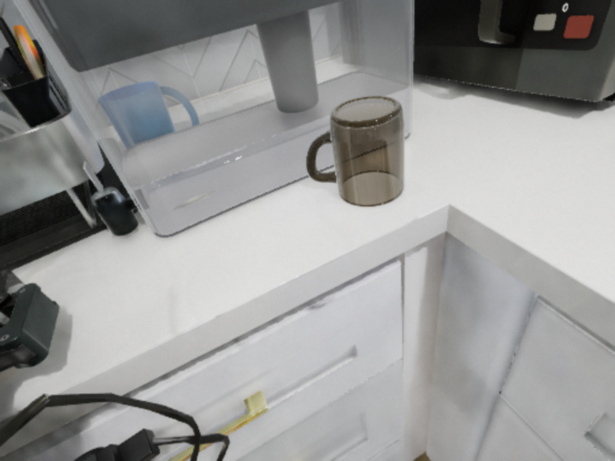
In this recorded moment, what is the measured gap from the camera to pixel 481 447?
52.6 centimetres

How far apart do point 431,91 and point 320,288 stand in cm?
43.0

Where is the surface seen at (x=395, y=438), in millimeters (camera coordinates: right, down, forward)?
(164, 386, 627)

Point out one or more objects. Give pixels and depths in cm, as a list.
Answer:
- orange handled utensil (24,40): 37.7 cm
- transparent brown mug (374,132): 29.8 cm

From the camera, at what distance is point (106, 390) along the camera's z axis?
10.29 inches

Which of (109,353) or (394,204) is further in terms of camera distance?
(394,204)

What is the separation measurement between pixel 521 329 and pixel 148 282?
372 mm

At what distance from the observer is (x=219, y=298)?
28.6 centimetres

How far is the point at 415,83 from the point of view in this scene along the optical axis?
24.07 inches

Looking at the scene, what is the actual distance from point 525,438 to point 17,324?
0.525 meters

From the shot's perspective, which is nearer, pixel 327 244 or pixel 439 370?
pixel 327 244

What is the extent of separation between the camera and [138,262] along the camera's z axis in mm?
345

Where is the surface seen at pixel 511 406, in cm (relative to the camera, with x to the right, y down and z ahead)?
(24.6, 21.3, 40.9)

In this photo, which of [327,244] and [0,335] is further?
[327,244]

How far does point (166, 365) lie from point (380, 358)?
0.279 m

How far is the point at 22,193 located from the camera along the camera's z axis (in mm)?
333

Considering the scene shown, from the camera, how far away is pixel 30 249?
1.267 feet

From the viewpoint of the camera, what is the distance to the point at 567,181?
0.325 metres
